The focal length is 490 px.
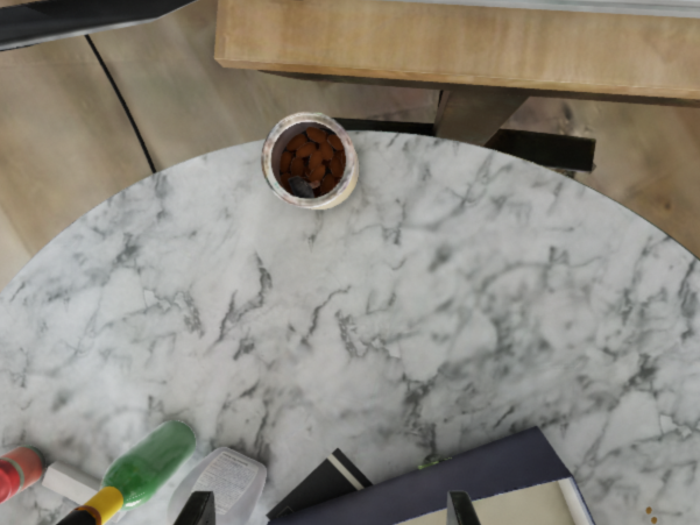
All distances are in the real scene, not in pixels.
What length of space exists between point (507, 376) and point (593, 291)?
0.389 ft

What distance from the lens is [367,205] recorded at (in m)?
0.50

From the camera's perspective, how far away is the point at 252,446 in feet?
1.72

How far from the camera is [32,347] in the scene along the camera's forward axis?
547 millimetres

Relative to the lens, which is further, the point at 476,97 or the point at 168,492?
the point at 476,97

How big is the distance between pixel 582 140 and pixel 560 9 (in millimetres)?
648

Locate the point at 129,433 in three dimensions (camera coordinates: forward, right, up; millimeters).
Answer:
(540, -243, -189)

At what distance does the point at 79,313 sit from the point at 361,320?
12.22 inches

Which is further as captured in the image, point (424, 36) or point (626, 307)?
point (424, 36)

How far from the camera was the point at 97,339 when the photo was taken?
0.54 metres

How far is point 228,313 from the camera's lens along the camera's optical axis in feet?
1.70

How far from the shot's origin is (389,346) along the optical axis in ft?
1.65

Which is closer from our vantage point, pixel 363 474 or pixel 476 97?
pixel 363 474

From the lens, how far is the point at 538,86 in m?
0.52

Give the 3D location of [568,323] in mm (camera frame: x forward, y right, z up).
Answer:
(480, 216, -60)

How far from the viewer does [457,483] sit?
420mm

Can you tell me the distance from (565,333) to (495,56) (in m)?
0.29
